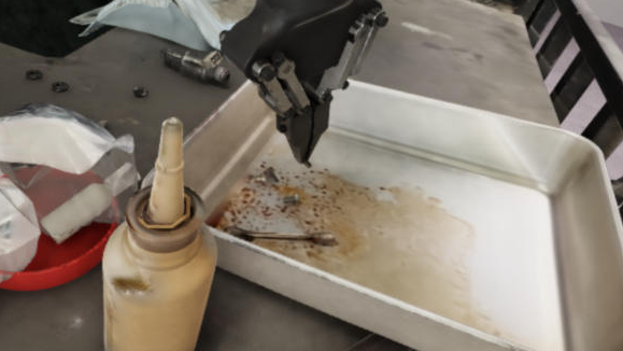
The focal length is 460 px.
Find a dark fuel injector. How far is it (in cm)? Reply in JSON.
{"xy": [185, 60], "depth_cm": 44.7}
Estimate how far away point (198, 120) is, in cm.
40.6
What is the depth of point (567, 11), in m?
0.687
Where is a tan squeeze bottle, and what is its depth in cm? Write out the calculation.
Pixel: (170, 306)
Edge pixels: (103, 301), (206, 303)
Span in pixels = sqrt((206 - 103)^2 + (303 - 301)^2) = 103 px
True span: about 4.4 cm
Distance = focal length * true span / span in pixels = 460 * 4.4 / 103 = 19.7 cm
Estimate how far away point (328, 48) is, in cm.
25.2
